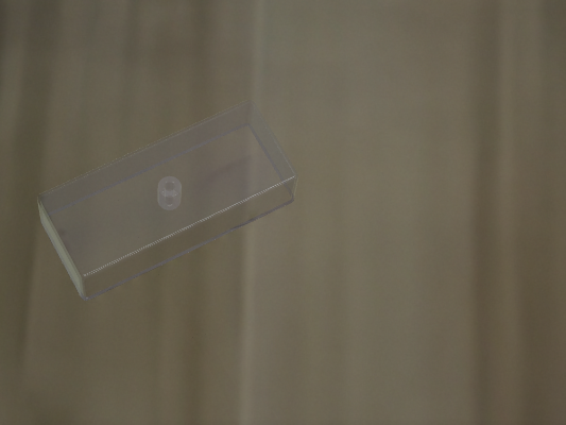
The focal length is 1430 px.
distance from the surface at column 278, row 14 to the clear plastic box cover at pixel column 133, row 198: 11 cm
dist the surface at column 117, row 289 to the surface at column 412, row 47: 16 cm
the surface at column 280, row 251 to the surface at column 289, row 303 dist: 2 cm
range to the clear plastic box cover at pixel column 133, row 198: 53 cm
